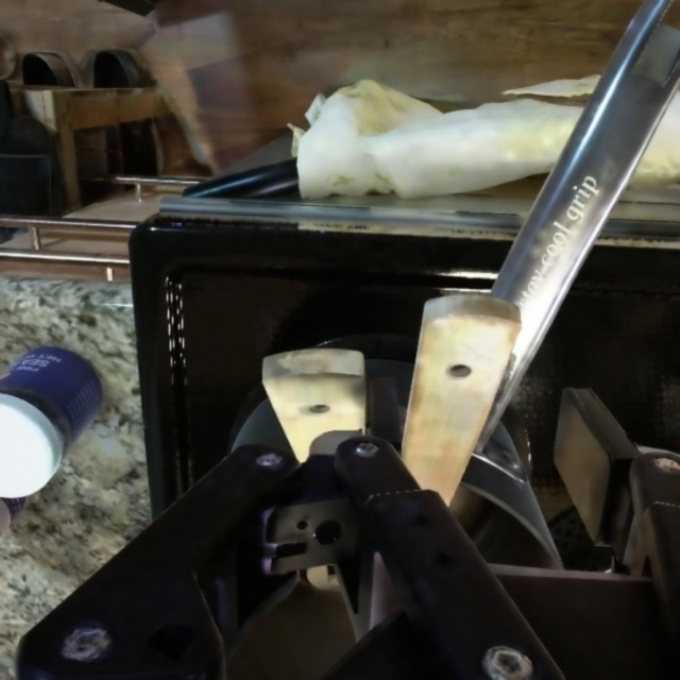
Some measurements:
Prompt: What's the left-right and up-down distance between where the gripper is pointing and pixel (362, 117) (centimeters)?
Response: 3.4 cm left and 7.7 cm up

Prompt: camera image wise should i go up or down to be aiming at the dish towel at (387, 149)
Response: Up

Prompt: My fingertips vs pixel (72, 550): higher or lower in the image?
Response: Higher

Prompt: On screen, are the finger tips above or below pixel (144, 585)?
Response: Above

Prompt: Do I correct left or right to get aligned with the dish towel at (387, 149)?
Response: Left

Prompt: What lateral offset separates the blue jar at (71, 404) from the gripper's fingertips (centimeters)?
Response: 21.4 cm left

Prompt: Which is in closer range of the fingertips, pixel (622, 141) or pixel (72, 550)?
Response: Pixel (622, 141)

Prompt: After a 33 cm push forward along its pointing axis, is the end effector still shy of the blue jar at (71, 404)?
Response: No

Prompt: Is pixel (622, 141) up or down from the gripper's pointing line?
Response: Up

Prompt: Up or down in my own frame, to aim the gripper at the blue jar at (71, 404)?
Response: Down

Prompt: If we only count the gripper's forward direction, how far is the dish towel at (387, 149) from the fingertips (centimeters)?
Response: 24.3 cm

